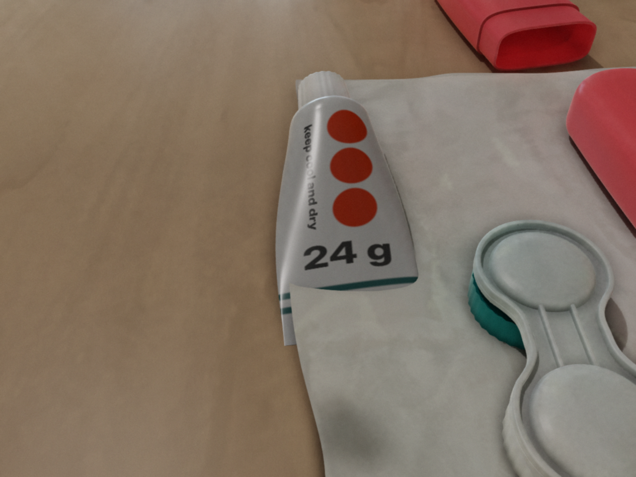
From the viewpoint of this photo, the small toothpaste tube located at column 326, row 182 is 0.15 meters away.
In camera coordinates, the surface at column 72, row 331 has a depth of 0.13 meters.
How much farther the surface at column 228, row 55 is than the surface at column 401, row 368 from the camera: 0.11 meters.
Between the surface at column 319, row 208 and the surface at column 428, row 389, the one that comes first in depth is the surface at column 428, row 389.
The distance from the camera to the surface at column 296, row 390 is 0.12 meters.
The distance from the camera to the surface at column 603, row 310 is 0.11 meters.
